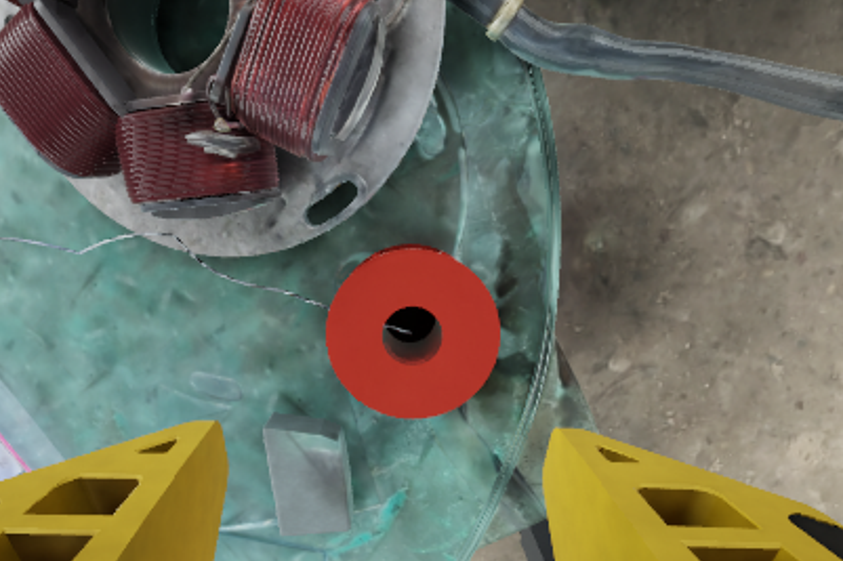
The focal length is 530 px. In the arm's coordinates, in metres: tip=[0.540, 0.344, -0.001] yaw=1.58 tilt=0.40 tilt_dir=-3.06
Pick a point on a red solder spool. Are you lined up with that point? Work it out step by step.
Red solder spool: at (379, 375)
Going straight down, the gripper lands at: (389, 368)
Gap right in the picture ≈ -0.003 m
Gap up in the picture ≈ -0.002 m
Picture right, in the arm's axes = (cos(yaw), sin(yaw)) = (cos(1.58), sin(1.58)) = (-0.009, 1.000)
Picture up, in the arm's axes = (-sin(yaw), cos(yaw)) = (-1.000, -0.009)
Move = gap right × picture right + gap up × picture up = -0.003 × (-0.009, 1.000) + (-0.002) × (-1.000, -0.009) = (0.002, -0.003) m
New position = tip + move = (0.540, 0.344) + (0.002, -0.003) = (0.542, 0.341) m
Distance to move = √(0.002² + (-0.003)²) = 0.004 m
Lined up (within 0.02 m)? 0.004 < 0.02, so yes
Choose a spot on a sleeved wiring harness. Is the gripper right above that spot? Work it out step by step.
Sleeved wiring harness: at (715, 68)
Going straight down, the gripper lands at: (389, 368)
Gap right in the picture ≈ 0.087 m
Gap up in the picture ≈ 0.081 m
Picture right, in the arm's axes = (cos(yaw), sin(yaw)) = (cos(1.58), sin(1.58)) = (-0.009, 1.000)
Picture up, in the arm's axes = (-sin(yaw), cos(yaw)) = (-1.000, -0.009)
Move = gap right × picture right + gap up × picture up = 0.087 × (-0.009, 1.000) + 0.081 × (-1.000, -0.009) = (-0.082, 0.086) m
New position = tip + move = (0.540, 0.344) + (-0.082, 0.086) = (0.458, 0.430) m
Distance to move = √((-0.082)² + 0.086²) = 0.119 m
Lined up (within 0.02 m)? 0.119 ≥ 0.02, so no
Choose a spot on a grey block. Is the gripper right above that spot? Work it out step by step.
Grey block: at (305, 465)
Going straight down, the gripper lands at: (389, 368)
Gap right in the picture ≈ -0.025 m
Gap up in the picture ≈ -0.034 m
Picture right, in the arm's axes = (cos(yaw), sin(yaw)) = (cos(1.58), sin(1.58)) = (-0.009, 1.000)
Picture up, in the arm's axes = (-sin(yaw), cos(yaw)) = (-1.000, -0.009)
Move = gap right × picture right + gap up × picture up = -0.025 × (-0.009, 1.000) + (-0.034) × (-1.000, -0.009) = (0.034, -0.025) m
New position = tip + move = (0.540, 0.344) + (0.034, -0.025) = (0.574, 0.319) m
Distance to move = √(0.034² + (-0.025)²) = 0.042 m
Lined up (within 0.02 m)? 0.042 ≥ 0.02, so no
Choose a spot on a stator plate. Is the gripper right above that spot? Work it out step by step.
Stator plate: at (114, 122)
Going straight down, the gripper lands at: (389, 368)
Gap right in the picture ≈ -0.066 m
Gap up in the picture ≈ 0.062 m
Picture right, in the arm's axes = (cos(yaw), sin(yaw)) = (cos(1.58), sin(1.58)) = (-0.009, 1.000)
Picture up, in the arm's axes = (-sin(yaw), cos(yaw)) = (-1.000, -0.009)
Move = gap right × picture right + gap up × picture up = -0.066 × (-0.009, 1.000) + 0.062 × (-1.000, -0.009) = (-0.061, -0.067) m
New position = tip + move = (0.540, 0.344) + (-0.061, -0.067) = (0.479, 0.277) m
Distance to move = √((-0.061)² + (-0.067)²) = 0.091 m
Lined up (within 0.02 m)? 0.091 ≥ 0.02, so no
